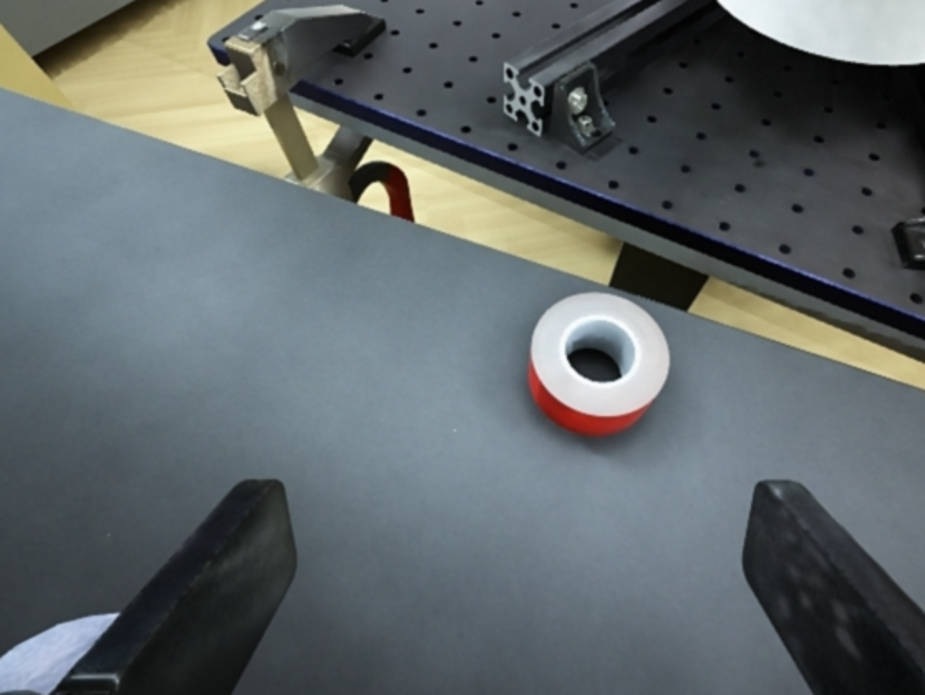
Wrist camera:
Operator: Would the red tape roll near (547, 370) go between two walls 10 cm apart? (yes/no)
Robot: yes
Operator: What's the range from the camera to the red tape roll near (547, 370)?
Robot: about 17.0 cm
